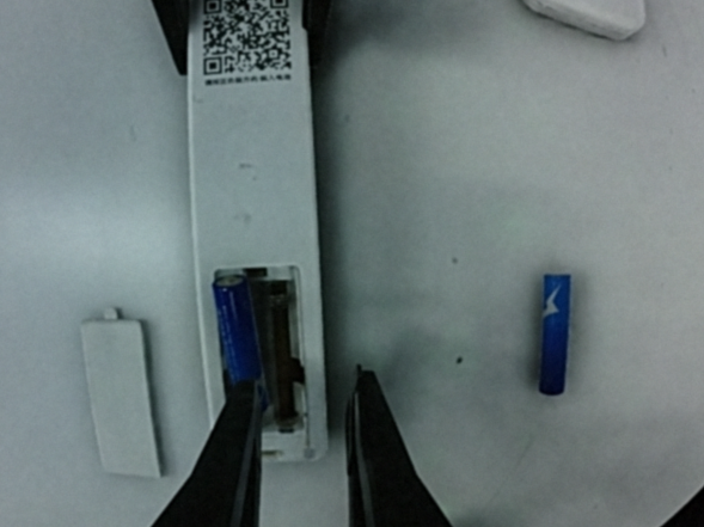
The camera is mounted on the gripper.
**Question:** Is the gripper to the left of point x=429, y=249 in the image? True or false?
**Answer:** True

**Question:** left/right distance from the fingertips to point x=320, y=259
I need it in metres.
**Answer:** Right by 0.006 meters

